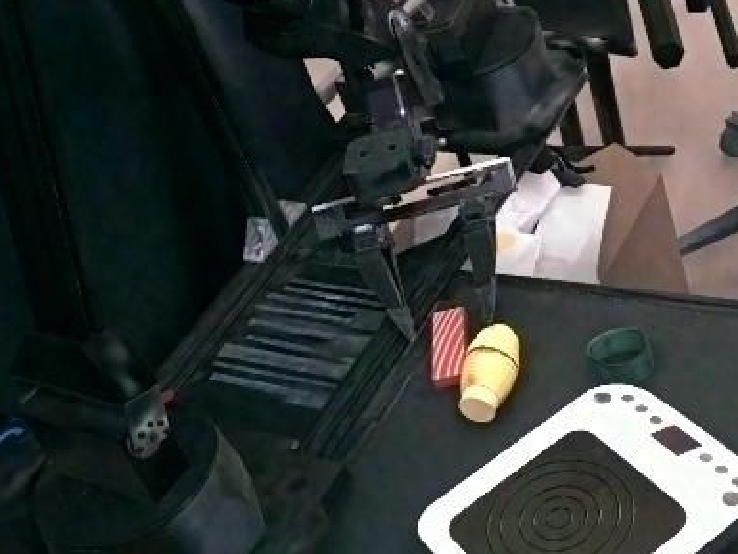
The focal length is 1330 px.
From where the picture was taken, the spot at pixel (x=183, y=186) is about 112 centimetres away.
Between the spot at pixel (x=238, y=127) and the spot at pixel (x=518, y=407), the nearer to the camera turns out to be the spot at pixel (x=518, y=407).
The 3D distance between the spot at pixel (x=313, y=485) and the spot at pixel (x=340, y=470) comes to 2 centimetres.
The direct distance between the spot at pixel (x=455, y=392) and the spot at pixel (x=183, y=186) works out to 31 centimetres.
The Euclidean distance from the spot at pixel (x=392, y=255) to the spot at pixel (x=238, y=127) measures 18 centimetres.
